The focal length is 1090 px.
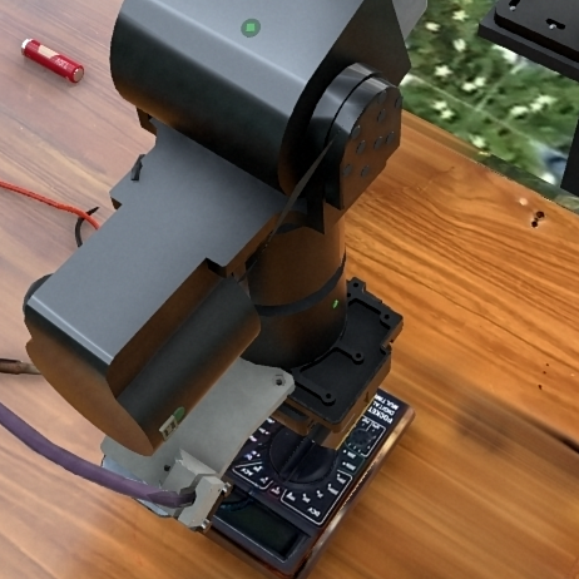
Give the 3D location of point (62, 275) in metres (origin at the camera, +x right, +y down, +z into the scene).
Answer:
(-0.071, -0.004, 0.346)

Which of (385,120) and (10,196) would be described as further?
(10,196)

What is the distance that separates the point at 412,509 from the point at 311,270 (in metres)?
0.26

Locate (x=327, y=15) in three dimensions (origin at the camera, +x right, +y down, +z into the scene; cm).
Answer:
(1.1, -7.7, 31.1)

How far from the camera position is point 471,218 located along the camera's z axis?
0.72 meters

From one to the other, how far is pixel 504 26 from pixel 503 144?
2.817 ft

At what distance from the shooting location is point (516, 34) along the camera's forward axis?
2.580 feet

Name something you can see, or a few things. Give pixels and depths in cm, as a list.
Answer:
- red probe cable (40, 198): 73.8 cm
- red battery (59, 68): 79.4 cm

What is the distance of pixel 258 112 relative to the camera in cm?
31.4

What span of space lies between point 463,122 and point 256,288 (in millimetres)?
1308

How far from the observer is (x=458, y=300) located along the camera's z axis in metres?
0.69

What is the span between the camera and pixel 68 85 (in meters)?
0.80

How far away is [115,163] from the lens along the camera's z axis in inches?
29.94

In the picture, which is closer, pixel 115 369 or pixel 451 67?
pixel 115 369

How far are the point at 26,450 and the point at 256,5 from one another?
1.313 ft

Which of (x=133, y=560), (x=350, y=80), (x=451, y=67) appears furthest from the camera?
(x=451, y=67)

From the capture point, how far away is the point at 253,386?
1.486 ft

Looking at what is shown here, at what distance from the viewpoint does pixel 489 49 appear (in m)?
1.73
